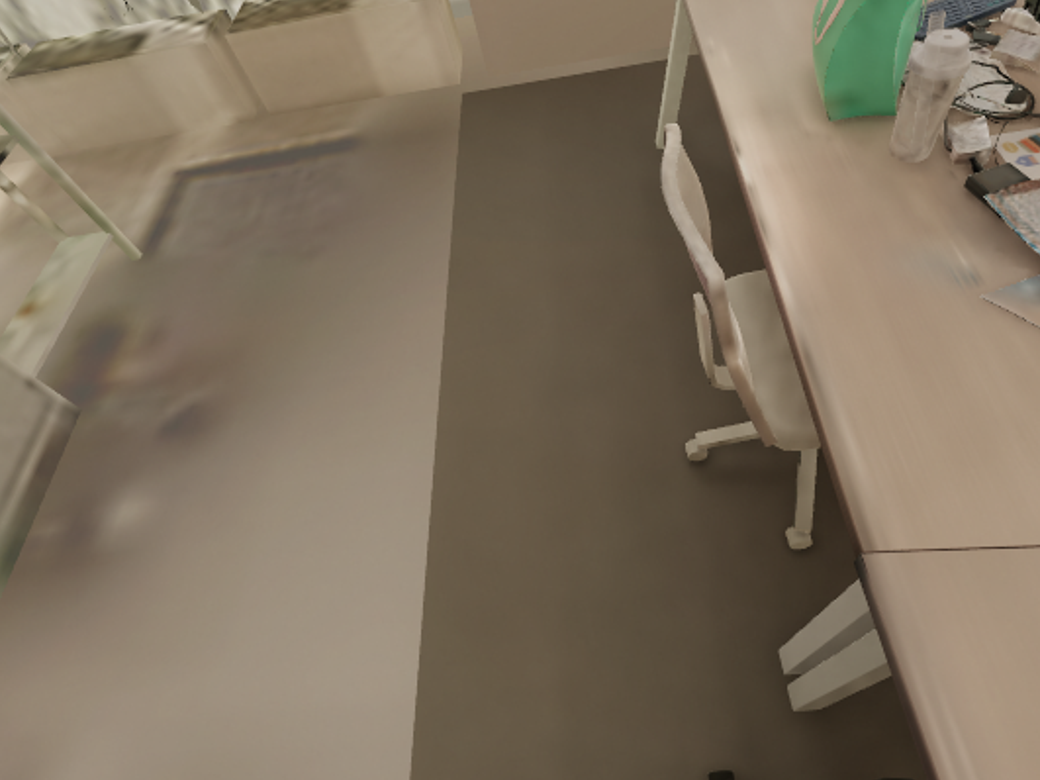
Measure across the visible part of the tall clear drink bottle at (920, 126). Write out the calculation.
True size ~ 15.1 cm
Edges: (911, 162), (934, 78)
Apparent size = sqrt((934 - 911)**2 + (162 - 78)**2) = 87 px
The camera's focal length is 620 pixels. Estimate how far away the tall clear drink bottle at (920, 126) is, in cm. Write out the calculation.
Distance from the camera = focal length * true size / apparent size = 620 * 15.1 / 87 = 107.6 cm
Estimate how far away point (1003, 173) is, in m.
1.059
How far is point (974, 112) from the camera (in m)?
1.184
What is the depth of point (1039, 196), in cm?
99.2
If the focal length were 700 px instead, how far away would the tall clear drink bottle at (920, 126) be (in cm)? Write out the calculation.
Distance from the camera = focal length * true size / apparent size = 700 * 15.1 / 87 = 121.5 cm
